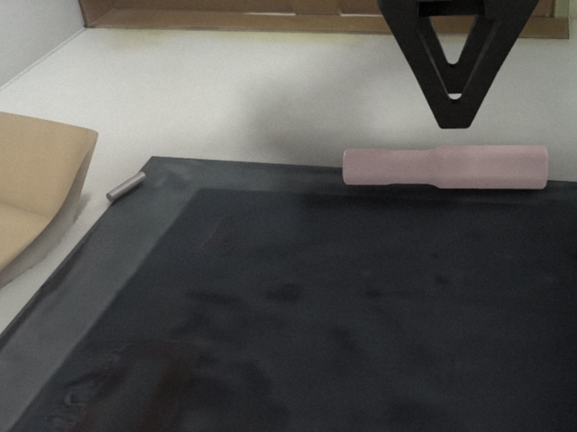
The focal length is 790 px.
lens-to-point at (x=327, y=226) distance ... 39.9 centimeters.
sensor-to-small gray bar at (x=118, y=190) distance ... 43.4 centimeters.
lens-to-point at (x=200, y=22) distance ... 67.9 centimeters.
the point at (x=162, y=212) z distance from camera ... 42.4 centimeters.
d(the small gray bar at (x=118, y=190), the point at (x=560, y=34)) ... 35.5 centimeters.
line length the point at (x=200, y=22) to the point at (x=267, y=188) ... 29.3 centimeters.
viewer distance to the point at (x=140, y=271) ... 38.0 centimeters.
